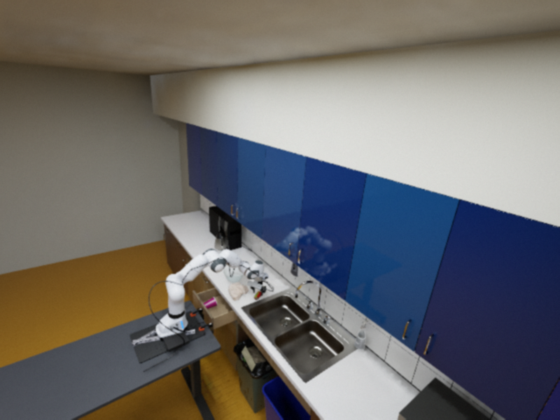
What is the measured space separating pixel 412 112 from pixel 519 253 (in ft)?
2.124

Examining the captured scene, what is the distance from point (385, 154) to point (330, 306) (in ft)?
4.860

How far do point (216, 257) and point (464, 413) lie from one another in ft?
5.409

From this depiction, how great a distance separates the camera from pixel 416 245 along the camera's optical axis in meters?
1.269

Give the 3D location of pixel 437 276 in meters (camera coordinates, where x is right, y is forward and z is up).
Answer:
(0.669, 1.226, -0.285)

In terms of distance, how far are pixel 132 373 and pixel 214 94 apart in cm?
228.0

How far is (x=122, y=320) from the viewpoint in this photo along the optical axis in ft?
11.017

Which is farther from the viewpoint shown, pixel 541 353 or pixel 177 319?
pixel 177 319

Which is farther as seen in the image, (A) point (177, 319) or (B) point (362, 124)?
(A) point (177, 319)

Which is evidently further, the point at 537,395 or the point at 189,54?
the point at 189,54

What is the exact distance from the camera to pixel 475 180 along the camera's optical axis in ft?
3.430

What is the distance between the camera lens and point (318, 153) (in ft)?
5.514

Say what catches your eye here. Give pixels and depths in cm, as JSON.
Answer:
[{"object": "door", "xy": [397, 241], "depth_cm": 134.4}]

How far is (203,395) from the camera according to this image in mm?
2576

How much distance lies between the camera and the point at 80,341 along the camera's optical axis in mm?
2032

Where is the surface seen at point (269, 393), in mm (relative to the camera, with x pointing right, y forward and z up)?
(-77, 2210, -1409)

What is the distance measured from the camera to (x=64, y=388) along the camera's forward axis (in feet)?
5.615

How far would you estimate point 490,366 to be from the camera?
110.3 centimetres
